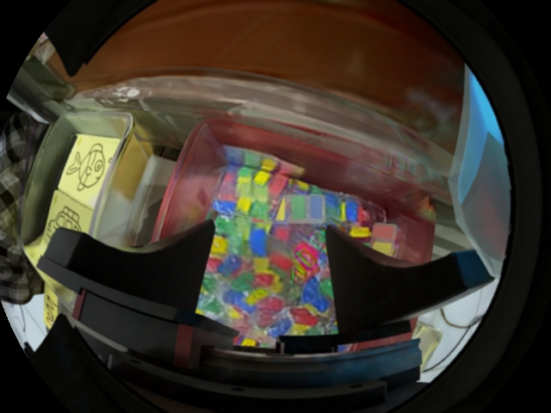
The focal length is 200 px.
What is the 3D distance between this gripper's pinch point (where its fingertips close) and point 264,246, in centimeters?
2.4

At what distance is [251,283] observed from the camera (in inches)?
5.75

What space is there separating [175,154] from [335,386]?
0.216 m

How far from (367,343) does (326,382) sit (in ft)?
0.538

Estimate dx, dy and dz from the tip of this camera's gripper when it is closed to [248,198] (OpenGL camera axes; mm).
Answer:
(-17, 17, -15)

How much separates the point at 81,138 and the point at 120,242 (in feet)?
0.563

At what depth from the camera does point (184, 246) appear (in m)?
0.100

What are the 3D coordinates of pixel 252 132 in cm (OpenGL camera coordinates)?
(-1.6, 5.2, -13.4)

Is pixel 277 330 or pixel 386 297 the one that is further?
pixel 277 330

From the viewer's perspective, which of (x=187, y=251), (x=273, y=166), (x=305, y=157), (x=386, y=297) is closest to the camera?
(x=386, y=297)

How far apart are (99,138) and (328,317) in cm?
32.6

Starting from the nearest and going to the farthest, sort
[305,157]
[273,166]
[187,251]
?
[187,251] → [305,157] → [273,166]

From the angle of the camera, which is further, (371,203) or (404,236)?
(371,203)

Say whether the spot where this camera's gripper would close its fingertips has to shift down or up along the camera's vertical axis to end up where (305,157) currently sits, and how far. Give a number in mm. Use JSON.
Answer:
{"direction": "up", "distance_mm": 47}

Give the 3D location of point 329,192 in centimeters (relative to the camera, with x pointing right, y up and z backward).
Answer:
(4.9, 1.3, -17.9)

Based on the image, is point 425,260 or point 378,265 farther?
point 425,260

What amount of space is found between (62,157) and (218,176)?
0.254 m

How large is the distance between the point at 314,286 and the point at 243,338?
7.7cm

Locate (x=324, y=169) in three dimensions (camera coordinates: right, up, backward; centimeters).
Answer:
(3.8, 2.9, -15.2)

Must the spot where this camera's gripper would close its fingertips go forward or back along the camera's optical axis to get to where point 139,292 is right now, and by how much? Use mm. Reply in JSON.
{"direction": "back", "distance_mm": 84}

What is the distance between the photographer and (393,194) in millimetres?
157

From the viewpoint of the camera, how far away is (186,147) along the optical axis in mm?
128

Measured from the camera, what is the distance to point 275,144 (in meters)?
0.141

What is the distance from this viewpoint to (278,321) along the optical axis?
149 mm

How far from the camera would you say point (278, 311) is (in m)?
0.147

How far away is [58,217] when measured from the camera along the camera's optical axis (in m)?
0.147

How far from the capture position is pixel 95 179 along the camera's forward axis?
0.534ft
